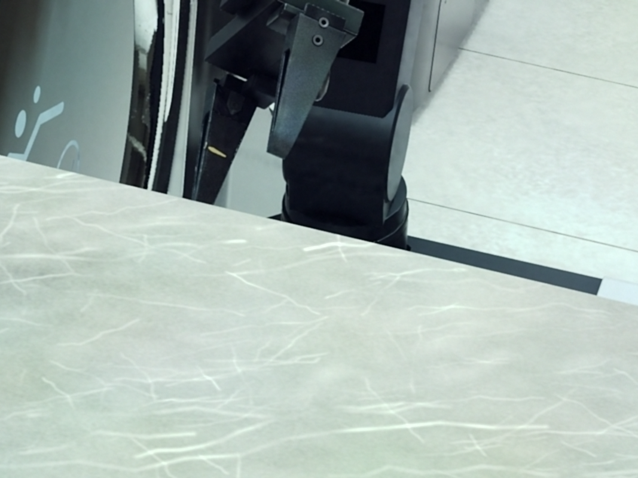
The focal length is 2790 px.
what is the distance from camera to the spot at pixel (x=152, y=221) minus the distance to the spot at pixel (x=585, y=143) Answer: about -5.9 ft
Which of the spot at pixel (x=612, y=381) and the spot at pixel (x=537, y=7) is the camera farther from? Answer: the spot at pixel (x=537, y=7)
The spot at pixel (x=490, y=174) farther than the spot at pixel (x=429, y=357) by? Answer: about 5.9 ft
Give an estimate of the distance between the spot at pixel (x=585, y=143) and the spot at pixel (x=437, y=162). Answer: about 0.6 ft
